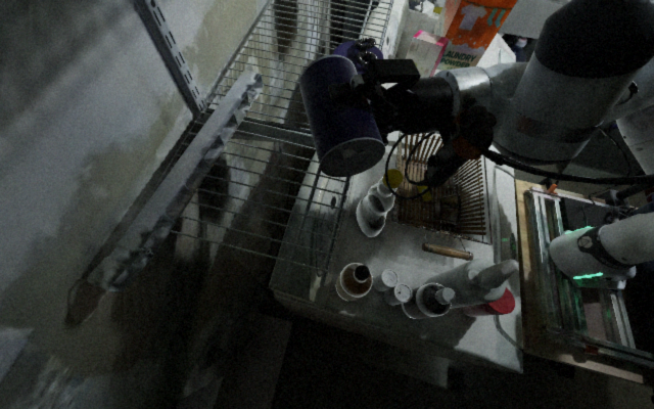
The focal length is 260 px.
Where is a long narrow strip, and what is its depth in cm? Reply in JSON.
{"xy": [127, 270], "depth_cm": 35.5}
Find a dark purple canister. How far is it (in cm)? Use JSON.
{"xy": [349, 148], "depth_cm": 30.3}
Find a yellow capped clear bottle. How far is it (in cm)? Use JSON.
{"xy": [375, 216], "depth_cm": 62.4}
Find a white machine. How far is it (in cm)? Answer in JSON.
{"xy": [507, 248], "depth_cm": 77.8}
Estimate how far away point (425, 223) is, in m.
0.746
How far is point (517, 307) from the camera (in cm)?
72.9
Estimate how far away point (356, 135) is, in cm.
29.1
